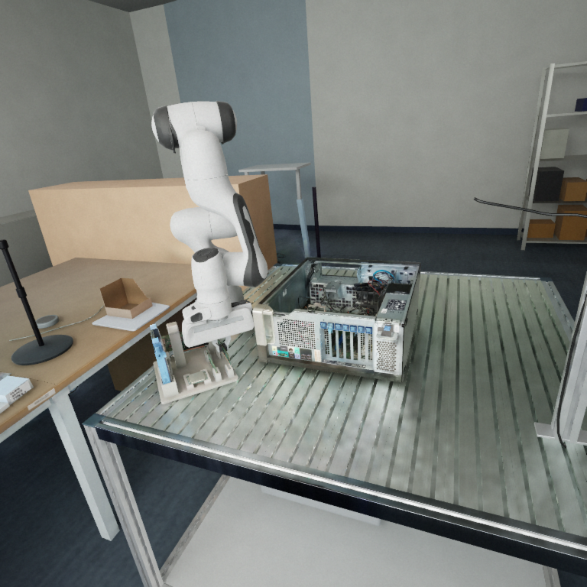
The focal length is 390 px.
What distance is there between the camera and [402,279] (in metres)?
1.319

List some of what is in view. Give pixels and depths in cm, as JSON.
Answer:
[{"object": "flat white slab", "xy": [137, 322], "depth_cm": 162.5}, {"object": "small box", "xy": [17, 390], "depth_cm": 120.1}, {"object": "hard drive", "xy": [160, 346], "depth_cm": 97.8}, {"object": "open cardboard box", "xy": [120, 292], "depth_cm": 177.1}]

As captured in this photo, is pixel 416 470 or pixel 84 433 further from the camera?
pixel 84 433

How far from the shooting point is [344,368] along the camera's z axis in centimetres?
105.8

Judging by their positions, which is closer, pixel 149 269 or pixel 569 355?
pixel 569 355

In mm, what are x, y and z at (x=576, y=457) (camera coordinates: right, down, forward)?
(553, 320, 759)

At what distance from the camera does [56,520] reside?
1.665 meters

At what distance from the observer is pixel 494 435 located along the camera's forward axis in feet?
2.715

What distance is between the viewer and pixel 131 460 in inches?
76.54

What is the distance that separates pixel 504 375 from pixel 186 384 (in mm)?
843

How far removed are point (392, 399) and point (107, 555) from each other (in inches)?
52.93

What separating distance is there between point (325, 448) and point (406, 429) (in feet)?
0.611

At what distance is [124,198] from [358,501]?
2186 millimetres

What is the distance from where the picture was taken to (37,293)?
81.88 inches

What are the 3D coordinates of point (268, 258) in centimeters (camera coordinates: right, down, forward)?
(-15.6, -21.8, 243.4)

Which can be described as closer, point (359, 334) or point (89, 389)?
point (359, 334)

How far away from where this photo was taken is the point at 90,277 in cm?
224.4

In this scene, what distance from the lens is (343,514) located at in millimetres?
1407
